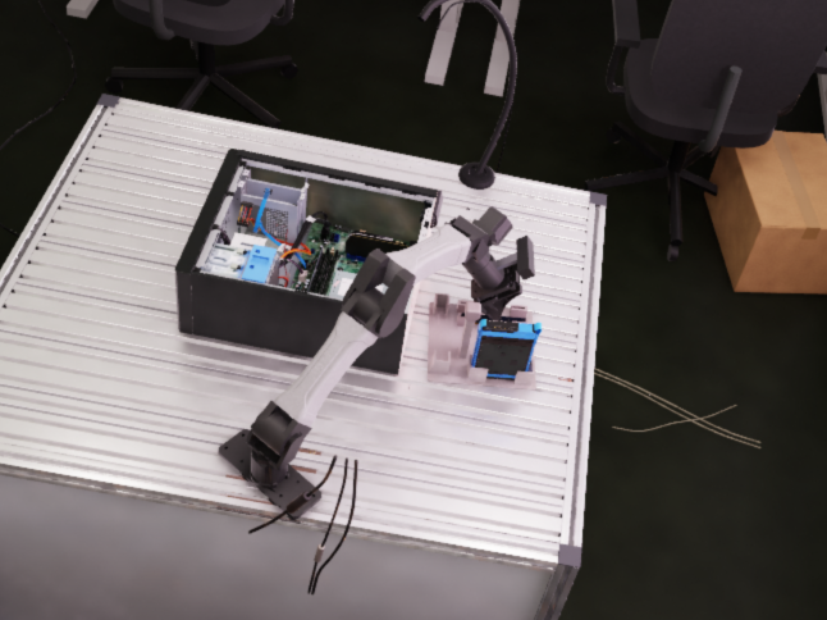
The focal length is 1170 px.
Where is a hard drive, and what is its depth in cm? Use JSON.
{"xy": [497, 343], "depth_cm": 222.6}
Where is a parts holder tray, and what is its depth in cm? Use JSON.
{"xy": [448, 351], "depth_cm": 228.9}
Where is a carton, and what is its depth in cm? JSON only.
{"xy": [787, 201], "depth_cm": 364.4}
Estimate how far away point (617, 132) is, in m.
4.113
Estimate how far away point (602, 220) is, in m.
2.694
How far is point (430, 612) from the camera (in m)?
2.264
